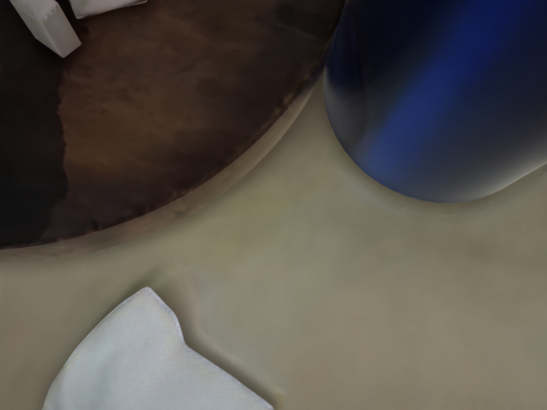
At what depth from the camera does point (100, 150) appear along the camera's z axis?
218mm

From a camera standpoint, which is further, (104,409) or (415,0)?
(104,409)

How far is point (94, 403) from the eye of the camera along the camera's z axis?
215mm

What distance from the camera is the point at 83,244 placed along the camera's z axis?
8.88 inches

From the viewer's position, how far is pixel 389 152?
0.225 m

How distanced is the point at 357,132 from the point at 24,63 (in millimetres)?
147

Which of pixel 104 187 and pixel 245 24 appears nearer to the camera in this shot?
pixel 104 187

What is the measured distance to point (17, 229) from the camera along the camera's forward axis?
209 mm

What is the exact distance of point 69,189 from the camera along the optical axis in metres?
0.213

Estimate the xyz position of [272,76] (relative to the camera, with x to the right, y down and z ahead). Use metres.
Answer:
(-0.001, -0.056, 0.229)

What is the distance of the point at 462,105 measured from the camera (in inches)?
6.59

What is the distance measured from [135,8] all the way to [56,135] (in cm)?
6.7

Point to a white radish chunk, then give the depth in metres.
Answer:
(51, 30), 0.206 metres

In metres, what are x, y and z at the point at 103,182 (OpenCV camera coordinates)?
(-0.069, -0.009, 0.215)

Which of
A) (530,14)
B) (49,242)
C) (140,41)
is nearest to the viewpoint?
(530,14)

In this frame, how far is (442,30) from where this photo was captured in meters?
0.147

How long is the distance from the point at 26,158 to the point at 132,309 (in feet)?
0.250

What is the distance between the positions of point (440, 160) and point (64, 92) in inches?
6.20
